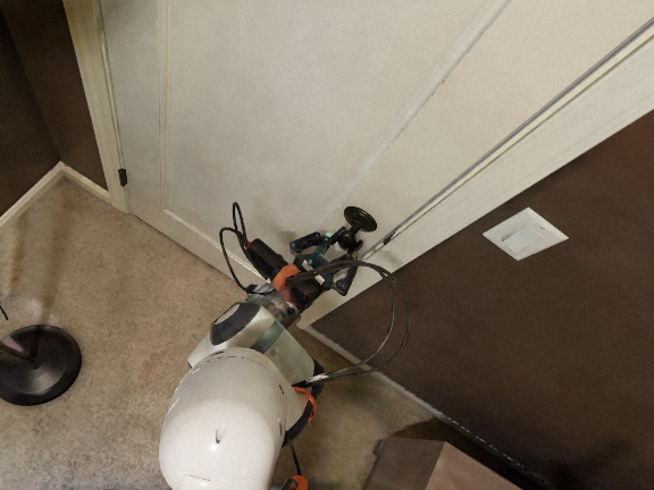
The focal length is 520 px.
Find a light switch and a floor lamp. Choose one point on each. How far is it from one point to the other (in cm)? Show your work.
Light switch: at (512, 244), depth ≈ 79.7 cm
Floor lamp: at (26, 381), depth ≈ 141.2 cm
Difference in the image plane ≈ 121.7 cm
Depth difference = 141.2 - 79.7 = 61.5 cm
Distance = √(difference in the image plane² + depth difference²) = √(121.7² + 61.5²) = 136.4 cm
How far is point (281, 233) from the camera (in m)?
1.247
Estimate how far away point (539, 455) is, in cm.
167.2
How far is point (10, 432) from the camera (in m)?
1.401
